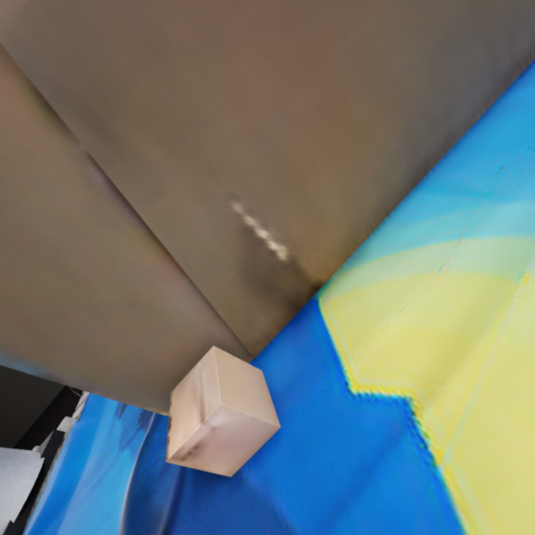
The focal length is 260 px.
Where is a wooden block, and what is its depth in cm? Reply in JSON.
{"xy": [205, 434], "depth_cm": 14.7}
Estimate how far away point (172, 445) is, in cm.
15.1
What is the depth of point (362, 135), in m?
0.163
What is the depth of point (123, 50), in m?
0.108
